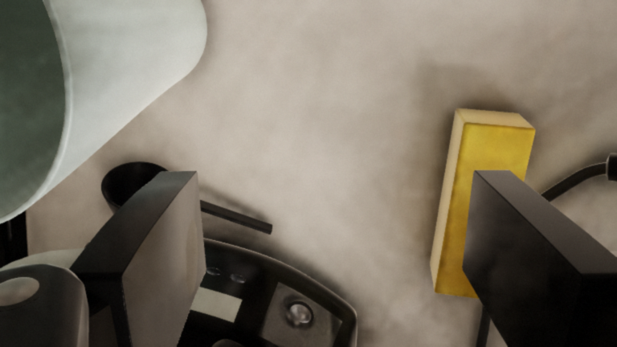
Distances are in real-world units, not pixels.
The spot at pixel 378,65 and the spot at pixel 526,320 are 0.165 m apart.
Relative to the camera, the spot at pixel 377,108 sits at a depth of 0.224 m.
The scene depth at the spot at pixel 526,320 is 0.067 m.
